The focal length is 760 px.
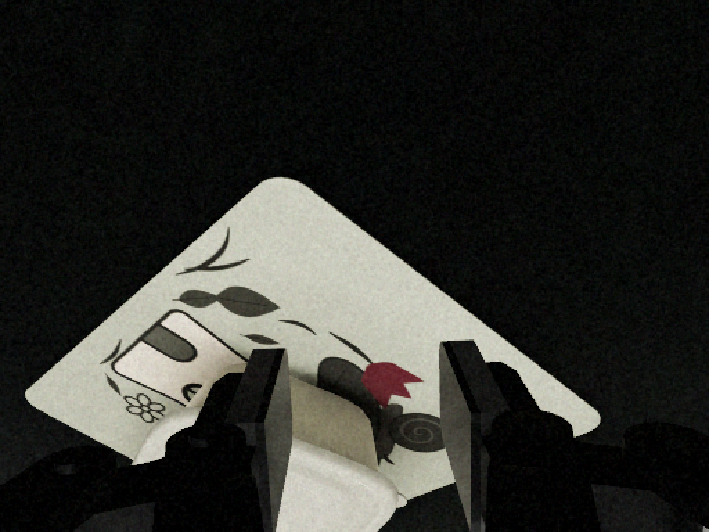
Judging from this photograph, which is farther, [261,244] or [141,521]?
[261,244]

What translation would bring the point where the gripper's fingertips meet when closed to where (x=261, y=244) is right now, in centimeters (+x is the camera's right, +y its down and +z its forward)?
(-4.2, -3.6, 16.5)

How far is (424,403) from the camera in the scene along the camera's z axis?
1.248 feet

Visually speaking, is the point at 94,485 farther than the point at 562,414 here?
No

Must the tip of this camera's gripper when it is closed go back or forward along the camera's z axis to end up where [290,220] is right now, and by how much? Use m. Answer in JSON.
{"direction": "forward", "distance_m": 0.153}

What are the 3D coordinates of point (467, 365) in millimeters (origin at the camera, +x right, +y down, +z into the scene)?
(21, 18, 141)

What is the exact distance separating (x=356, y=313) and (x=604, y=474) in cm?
23.4

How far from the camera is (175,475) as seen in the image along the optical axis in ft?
0.343

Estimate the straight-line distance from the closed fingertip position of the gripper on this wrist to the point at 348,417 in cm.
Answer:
22.5

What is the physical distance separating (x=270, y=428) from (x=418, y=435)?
0.933ft

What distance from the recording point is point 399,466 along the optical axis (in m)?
0.427

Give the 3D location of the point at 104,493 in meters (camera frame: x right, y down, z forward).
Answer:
(-0.035, 0.032, 0.106)

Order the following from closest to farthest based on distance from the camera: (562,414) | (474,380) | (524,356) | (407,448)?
(474,380)
(524,356)
(562,414)
(407,448)

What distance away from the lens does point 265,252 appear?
1.058ft

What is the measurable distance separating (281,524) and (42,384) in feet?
0.524

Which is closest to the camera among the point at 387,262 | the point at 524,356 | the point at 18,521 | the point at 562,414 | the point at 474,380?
the point at 18,521

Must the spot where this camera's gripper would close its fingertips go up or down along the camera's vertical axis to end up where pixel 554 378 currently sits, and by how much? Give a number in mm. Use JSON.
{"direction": "down", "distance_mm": 25}

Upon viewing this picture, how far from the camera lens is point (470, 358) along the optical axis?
0.144 m

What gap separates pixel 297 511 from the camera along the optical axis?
0.380m

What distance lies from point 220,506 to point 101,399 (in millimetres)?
370

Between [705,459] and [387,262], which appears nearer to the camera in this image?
[705,459]

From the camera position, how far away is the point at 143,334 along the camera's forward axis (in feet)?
1.245

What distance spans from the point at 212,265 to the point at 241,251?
0.018 m

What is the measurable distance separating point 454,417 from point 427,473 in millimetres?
302

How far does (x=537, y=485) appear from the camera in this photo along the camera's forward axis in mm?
89

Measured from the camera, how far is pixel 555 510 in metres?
0.084

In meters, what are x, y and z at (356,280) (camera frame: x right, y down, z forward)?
(0.001, 0.006, 0.325)
